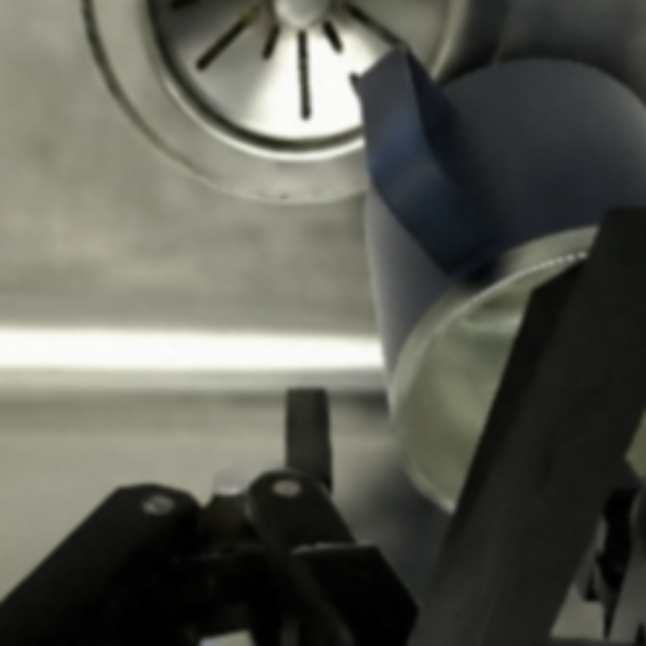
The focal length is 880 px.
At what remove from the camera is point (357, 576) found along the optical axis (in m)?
0.099

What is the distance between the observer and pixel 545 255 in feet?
0.605

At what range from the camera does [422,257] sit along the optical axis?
8.42 inches

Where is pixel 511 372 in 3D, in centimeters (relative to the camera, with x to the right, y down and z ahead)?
(1.7, 0.5, 8.2)

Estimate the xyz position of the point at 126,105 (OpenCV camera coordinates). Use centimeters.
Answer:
(-5.8, -6.3, 26.8)

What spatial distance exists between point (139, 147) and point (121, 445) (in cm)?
9.7

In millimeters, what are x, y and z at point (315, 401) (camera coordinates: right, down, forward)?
(-2, 15, 162)

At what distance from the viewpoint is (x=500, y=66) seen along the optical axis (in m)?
0.256

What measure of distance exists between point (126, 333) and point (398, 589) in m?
0.227

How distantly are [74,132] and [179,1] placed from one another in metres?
0.048

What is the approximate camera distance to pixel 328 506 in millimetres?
121

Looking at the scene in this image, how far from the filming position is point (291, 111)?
28.2cm

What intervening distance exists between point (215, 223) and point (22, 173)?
0.062 metres

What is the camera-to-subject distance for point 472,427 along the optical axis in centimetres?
25.9

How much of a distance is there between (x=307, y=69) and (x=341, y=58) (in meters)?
0.011

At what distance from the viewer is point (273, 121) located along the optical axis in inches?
11.09

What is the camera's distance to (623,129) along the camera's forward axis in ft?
0.747
